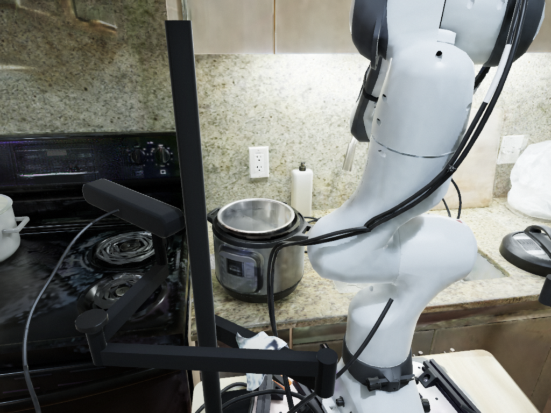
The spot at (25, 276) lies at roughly 1001 millimeters from the camera.
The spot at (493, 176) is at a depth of 1499 millimeters.
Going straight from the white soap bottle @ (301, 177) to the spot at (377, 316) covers 811 millimeters.
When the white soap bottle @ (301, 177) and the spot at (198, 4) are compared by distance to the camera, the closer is the spot at (198, 4).
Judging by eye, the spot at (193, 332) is 900 millimeters from the camera.
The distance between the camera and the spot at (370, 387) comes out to 613 millimeters.
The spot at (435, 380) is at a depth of 809 millimeters.
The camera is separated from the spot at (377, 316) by 612 millimeters.
